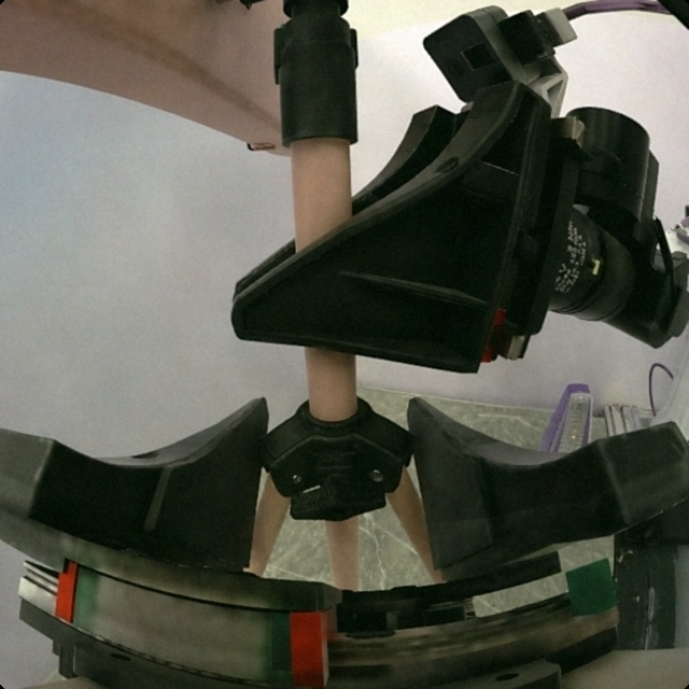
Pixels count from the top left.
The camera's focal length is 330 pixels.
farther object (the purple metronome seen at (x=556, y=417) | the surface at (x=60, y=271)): the purple metronome seen at (x=556, y=417)
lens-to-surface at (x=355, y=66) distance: 0.080 metres
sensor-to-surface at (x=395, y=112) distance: 0.577 metres
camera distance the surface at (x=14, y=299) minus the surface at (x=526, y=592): -0.050 metres
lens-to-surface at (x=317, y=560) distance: 0.464 metres
